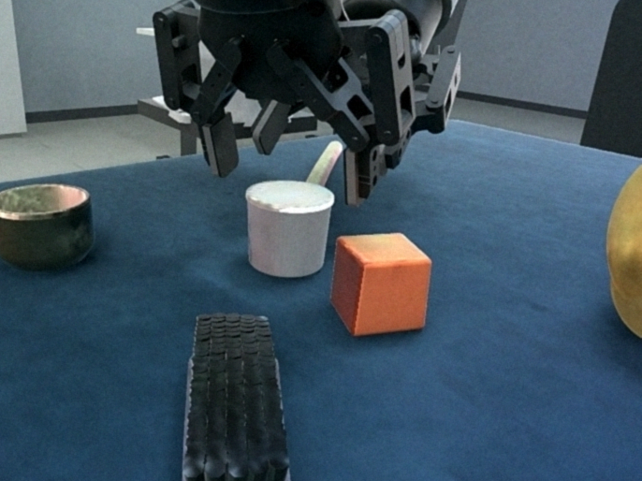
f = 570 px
width of the orange cube in scene: 5.3 cm
the orange cube z-depth: 28.6 cm
measured depth of the white round container near (x=272, y=252): 34.3 cm
the orange cube near (x=386, y=299)–the wooden drumstick near (x=332, y=150) distance: 33.6 cm
estimated 3D distance, the small bowl near (x=21, y=236) to the white round container near (x=272, y=252): 14.5 cm
the small bowl/the wooden drumstick closer to camera: the small bowl
